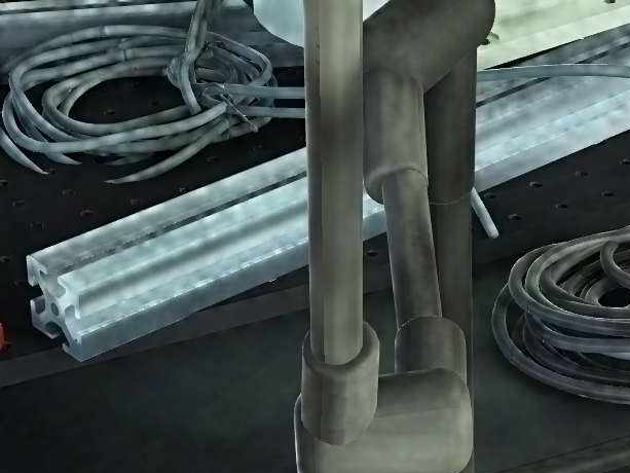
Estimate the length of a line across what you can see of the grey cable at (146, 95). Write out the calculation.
Physical size: about 13.9 cm
Edge pixels: (7, 131), (271, 64)
Size in the image = sqrt((271 - 7)^2 + (131 - 64)^2) = 272 px
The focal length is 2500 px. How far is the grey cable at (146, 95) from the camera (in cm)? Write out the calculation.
Distance from the camera = focal length * physical size / size in the image = 2500 * 13.9 / 272 = 127.8 cm
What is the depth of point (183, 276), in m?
1.116
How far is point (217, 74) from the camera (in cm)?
131.1
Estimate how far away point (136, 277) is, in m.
1.080
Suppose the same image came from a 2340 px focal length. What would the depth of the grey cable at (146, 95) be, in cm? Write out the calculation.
Distance from the camera = focal length * physical size / size in the image = 2340 * 13.9 / 272 = 119.6 cm
